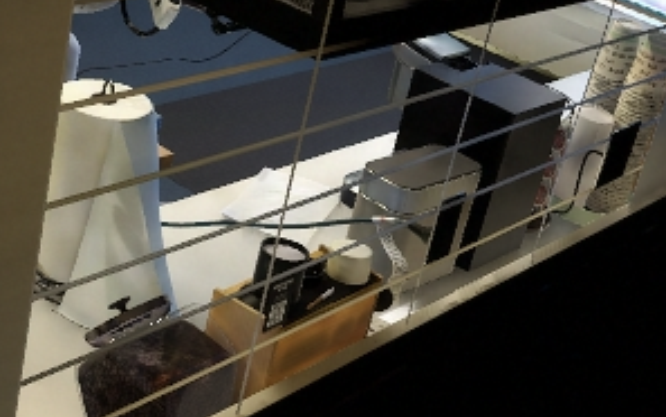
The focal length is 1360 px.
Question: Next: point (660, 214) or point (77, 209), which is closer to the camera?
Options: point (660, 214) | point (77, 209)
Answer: point (77, 209)

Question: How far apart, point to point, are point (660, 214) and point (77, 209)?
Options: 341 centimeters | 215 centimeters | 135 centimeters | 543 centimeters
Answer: 135 centimeters

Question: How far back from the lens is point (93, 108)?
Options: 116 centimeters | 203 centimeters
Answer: 203 centimeters

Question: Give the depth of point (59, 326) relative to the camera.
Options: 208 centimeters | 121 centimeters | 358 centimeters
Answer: 208 centimeters

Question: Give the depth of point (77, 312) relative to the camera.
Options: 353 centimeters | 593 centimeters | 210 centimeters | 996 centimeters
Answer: 210 centimeters

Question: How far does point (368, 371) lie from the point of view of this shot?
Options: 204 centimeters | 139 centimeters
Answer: 204 centimeters

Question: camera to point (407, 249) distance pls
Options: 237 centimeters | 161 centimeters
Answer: 237 centimeters

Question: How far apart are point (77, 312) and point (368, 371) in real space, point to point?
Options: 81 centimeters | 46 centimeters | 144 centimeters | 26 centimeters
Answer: 46 centimeters

